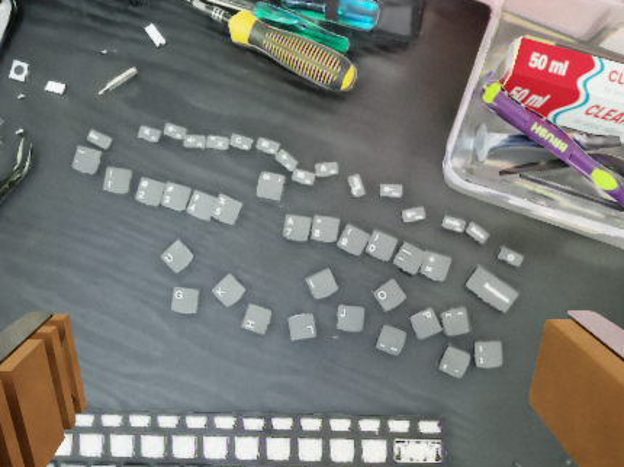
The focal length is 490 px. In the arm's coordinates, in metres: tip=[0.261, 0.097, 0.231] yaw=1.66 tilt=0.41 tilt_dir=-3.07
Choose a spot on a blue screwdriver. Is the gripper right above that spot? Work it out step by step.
Blue screwdriver: at (363, 13)
Where the gripper would land: (292, 318)
Offset right in the image ≈ 0.040 m
Offset up in the image ≈ 0.175 m
Image right, in the arm's axes = (cos(yaw), sin(yaw)) = (cos(1.66), sin(1.66)) = (-0.089, 0.996)
Image up, in the arm's axes = (-sin(yaw), cos(yaw)) = (-0.996, -0.089)
Move = offset right · image right + offset up · image up = 0.040 · (-0.089, 0.996) + 0.175 · (-0.996, -0.089) = (-0.178, 0.024) m
Target = tip + move = (0.261, 0.097) + (-0.178, 0.024) = (0.083, 0.121) m
Distance to move = √((-0.178)² + 0.024²) = 0.180 m
Lined up (within 0.02 m)? 0.180 ≥ 0.02, so no
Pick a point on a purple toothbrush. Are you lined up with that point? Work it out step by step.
Purple toothbrush: at (543, 134)
Where the gripper would land: (292, 318)
Offset right in the image ≈ 0.138 m
Offset up in the image ≈ 0.102 m
Image right, in the arm's axes = (cos(yaw), sin(yaw)) = (cos(1.66), sin(1.66)) = (-0.089, 0.996)
Image up, in the arm's axes = (-sin(yaw), cos(yaw)) = (-0.996, -0.089)
Move = offset right · image right + offset up · image up = 0.138 · (-0.089, 0.996) + 0.102 · (-0.996, -0.089) = (-0.114, 0.128) m
Target = tip + move = (0.261, 0.097) + (-0.114, 0.128) = (0.147, 0.225) m
Distance to move = √((-0.114)² + 0.128²) = 0.171 m
Lined up (within 0.02 m)? 0.171 ≥ 0.02, so no
